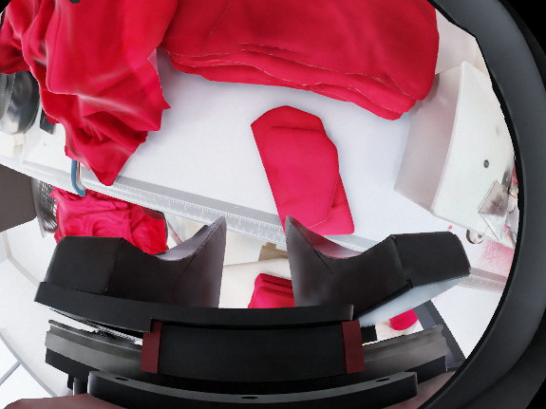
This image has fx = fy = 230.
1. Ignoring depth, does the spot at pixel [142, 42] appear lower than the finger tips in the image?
no
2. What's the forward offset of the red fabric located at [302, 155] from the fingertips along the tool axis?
10.3 centimeters
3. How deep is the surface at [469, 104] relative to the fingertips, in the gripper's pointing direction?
4.7 centimeters
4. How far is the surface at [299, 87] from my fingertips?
16.0 centimeters
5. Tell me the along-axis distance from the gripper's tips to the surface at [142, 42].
10.0 centimeters
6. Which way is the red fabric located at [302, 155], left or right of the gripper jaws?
right
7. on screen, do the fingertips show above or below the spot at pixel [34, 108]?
below
